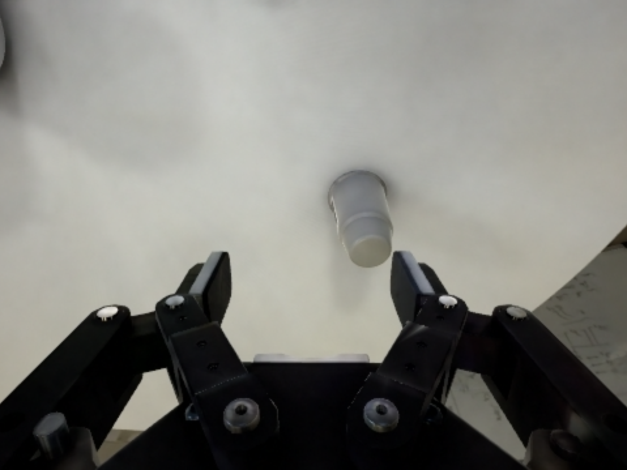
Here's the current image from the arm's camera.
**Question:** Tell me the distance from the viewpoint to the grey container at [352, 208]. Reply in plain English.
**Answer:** 10.5 inches or so.

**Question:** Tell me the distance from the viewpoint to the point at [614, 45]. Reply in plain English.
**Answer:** 9.7 inches or so.

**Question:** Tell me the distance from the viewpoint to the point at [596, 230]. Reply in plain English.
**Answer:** 13.4 inches or so.

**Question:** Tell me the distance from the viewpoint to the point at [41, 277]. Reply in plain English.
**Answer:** 13.8 inches or so.

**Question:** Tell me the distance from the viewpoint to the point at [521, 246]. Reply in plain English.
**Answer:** 13.8 inches or so.

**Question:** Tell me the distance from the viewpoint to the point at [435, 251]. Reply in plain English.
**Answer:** 13.8 inches or so.

